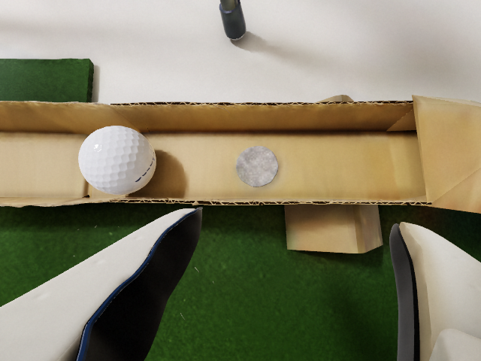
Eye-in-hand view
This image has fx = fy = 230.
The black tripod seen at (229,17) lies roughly 18 cm from the fingertips.
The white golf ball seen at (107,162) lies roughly 9 cm from the fingertips.
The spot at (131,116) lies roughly 12 cm from the fingertips.
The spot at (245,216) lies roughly 10 cm from the fingertips.
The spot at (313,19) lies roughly 23 cm from the fingertips.
